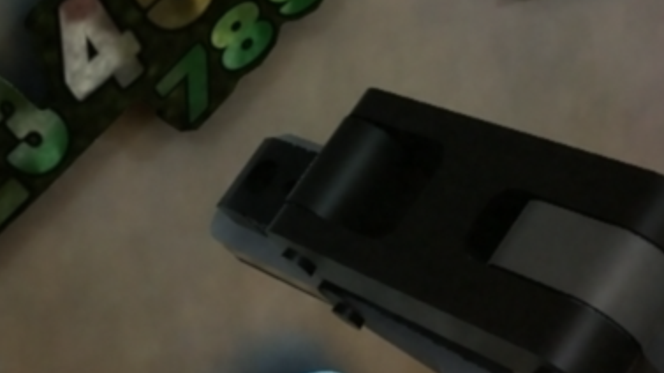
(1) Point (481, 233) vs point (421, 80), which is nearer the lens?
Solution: Pretty sure it's point (481, 233).
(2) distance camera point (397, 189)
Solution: About 7.7 in from the camera.
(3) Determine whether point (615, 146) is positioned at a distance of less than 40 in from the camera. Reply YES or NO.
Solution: YES.
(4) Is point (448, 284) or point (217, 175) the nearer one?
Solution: Point (448, 284) is in front.
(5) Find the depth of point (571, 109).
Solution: 16.9 in from the camera.
